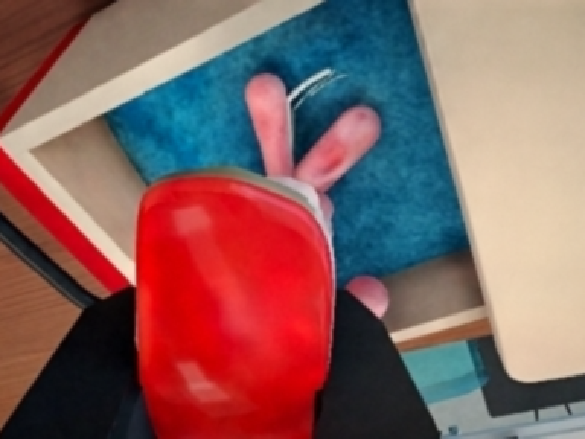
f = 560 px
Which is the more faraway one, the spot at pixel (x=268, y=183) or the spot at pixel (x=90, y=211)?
spot at pixel (x=90, y=211)
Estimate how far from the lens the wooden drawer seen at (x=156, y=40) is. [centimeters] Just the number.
13.2
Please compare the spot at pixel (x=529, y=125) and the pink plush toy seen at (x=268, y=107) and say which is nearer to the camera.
spot at pixel (x=529, y=125)
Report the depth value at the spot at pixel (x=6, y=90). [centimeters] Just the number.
22.1
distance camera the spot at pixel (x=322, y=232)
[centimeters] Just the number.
7.7
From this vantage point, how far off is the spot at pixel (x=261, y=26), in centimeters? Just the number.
11.7
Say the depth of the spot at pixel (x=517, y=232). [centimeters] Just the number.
13.0
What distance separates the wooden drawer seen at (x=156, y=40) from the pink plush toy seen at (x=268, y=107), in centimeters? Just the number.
3.6
